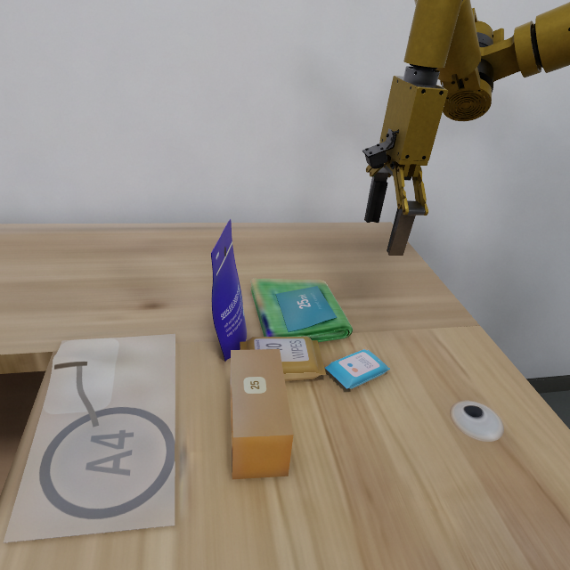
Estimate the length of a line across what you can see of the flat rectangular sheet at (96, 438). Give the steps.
True size ≈ 17.9 cm
Opposite edges: (33, 438), (175, 438)
Size in pixels = 175 - 33 = 142 px
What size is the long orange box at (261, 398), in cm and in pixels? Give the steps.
True size ≈ 16.7 cm
Opposite edges: (260, 349), (263, 477)
Size in pixels = sqrt((263 - 260)^2 + (477 - 349)^2) = 128 px
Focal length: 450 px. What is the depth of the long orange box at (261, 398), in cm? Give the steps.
Depth = focal length * true size / size in pixels = 450 * 16.7 / 128 = 58.7 cm
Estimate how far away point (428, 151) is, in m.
0.58
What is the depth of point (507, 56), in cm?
69.5
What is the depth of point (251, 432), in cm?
52.3
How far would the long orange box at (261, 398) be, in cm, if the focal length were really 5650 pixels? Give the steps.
Depth = focal length * true size / size in pixels = 5650 * 16.7 / 128 = 737.1 cm
